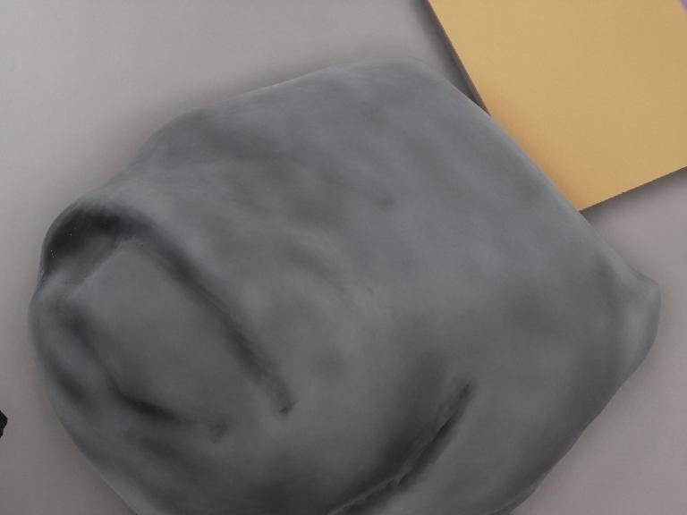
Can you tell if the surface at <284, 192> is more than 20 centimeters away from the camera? nope
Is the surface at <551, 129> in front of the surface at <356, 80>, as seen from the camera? nope
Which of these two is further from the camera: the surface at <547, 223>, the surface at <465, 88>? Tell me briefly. Probably the surface at <465, 88>.
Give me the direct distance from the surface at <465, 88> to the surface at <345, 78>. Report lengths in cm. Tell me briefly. About 3.9 centimeters.
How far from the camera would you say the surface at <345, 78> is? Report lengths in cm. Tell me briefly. 12.5 centimeters or so.
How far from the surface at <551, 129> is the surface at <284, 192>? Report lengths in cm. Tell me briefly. Roughly 5.9 centimeters in a straight line.
